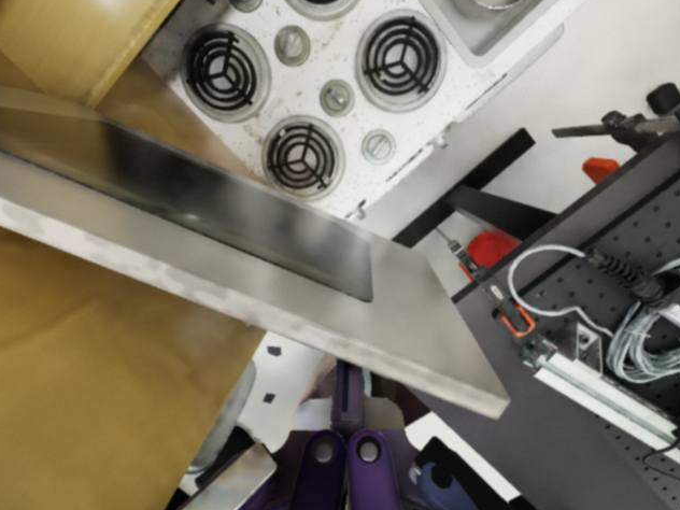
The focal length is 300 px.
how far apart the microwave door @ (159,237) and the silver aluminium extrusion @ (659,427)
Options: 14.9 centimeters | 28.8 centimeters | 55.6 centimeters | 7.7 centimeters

55.6 centimeters

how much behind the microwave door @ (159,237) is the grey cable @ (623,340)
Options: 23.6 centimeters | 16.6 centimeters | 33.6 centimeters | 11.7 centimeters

23.6 centimeters

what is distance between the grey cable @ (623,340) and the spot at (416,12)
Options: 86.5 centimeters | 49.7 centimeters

49.7 centimeters

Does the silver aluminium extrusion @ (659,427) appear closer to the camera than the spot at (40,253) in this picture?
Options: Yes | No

No

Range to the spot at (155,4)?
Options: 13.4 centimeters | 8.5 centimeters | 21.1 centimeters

21.1 centimeters

